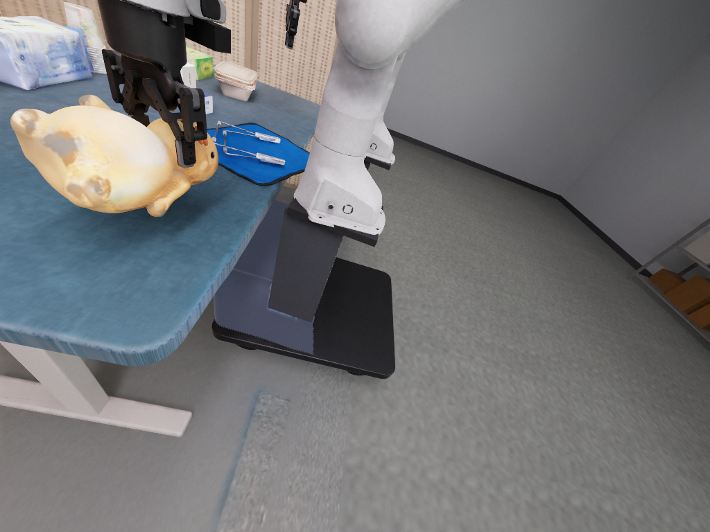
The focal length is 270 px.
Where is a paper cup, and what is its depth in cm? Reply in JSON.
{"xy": [92, 37], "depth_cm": 73.2}
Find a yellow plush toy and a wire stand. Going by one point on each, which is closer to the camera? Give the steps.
Yellow plush toy: at (69, 156), depth ≈ 28.2 cm
Wire stand: at (263, 156), depth ≈ 68.4 cm
Depths: 28.2 < 68.4
Answer: yellow plush toy
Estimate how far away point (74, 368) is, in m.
0.650
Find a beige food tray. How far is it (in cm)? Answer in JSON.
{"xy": [230, 88], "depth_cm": 96.3}
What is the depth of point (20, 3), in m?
1.022
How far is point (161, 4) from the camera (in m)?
0.267
